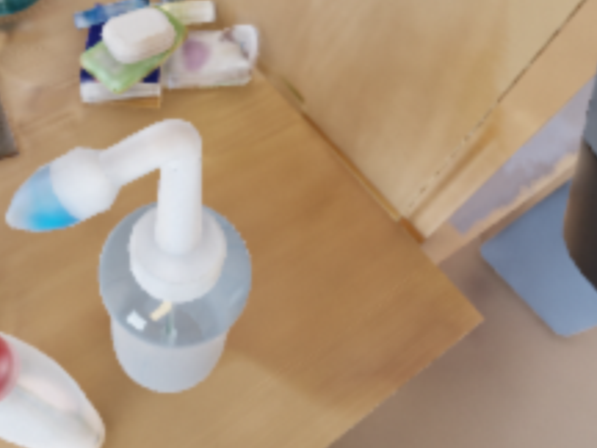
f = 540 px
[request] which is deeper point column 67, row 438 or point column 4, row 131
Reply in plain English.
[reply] Checking point column 67, row 438 against point column 4, row 131, the farther from the camera turns out to be point column 4, row 131.
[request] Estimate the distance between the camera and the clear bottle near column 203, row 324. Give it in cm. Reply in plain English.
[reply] Judging by eye, the clear bottle near column 203, row 324 is 22.4 cm from the camera.
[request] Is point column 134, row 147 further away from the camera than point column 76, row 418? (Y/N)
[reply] N
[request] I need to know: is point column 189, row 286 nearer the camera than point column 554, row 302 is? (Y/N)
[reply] Y
